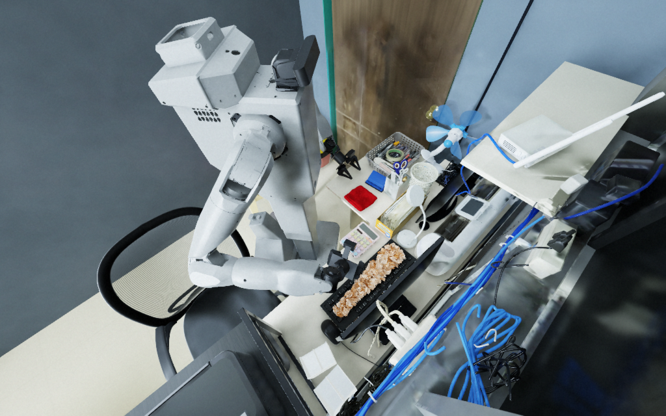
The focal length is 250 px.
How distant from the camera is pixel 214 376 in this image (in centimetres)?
53.5

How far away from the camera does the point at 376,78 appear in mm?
1592

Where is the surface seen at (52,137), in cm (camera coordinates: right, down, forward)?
(-134.7, -33.9, 121.3)

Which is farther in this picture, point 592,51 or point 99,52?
point 99,52

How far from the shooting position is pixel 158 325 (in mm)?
1114

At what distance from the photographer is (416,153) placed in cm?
147.7

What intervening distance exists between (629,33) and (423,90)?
2.525 ft

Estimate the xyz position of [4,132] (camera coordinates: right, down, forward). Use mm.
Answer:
(-1430, -327, 1099)

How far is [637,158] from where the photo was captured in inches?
22.41

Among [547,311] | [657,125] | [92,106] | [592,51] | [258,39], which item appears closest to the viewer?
[547,311]

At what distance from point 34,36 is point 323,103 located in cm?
156.2

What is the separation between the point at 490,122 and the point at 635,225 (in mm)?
868

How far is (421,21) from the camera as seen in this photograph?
3.887 feet

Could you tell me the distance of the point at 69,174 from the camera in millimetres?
1347

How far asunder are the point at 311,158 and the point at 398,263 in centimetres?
60.6

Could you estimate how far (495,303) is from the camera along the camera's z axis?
18.48 inches

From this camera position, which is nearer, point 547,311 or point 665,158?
point 547,311
